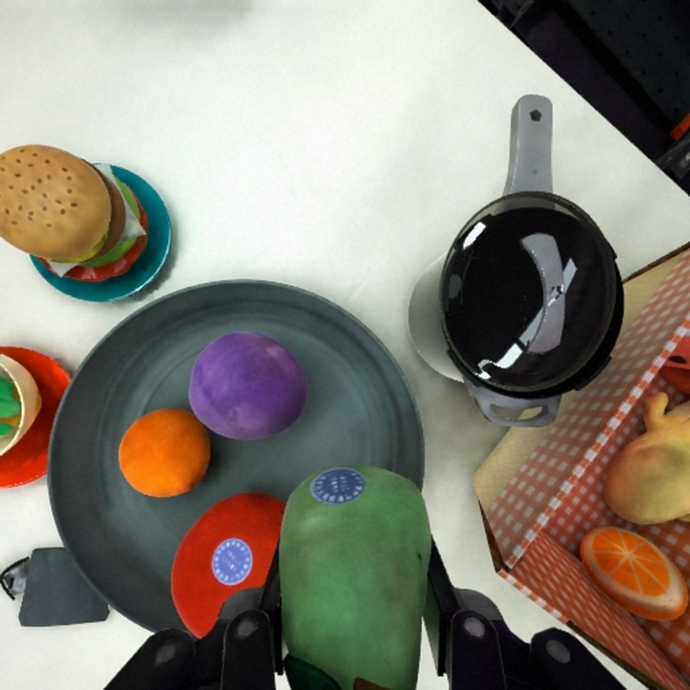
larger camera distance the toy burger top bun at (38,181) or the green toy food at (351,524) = the toy burger top bun
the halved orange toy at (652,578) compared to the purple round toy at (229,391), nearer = the purple round toy
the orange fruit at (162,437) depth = 192 millimetres
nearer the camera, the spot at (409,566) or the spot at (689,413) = the spot at (409,566)
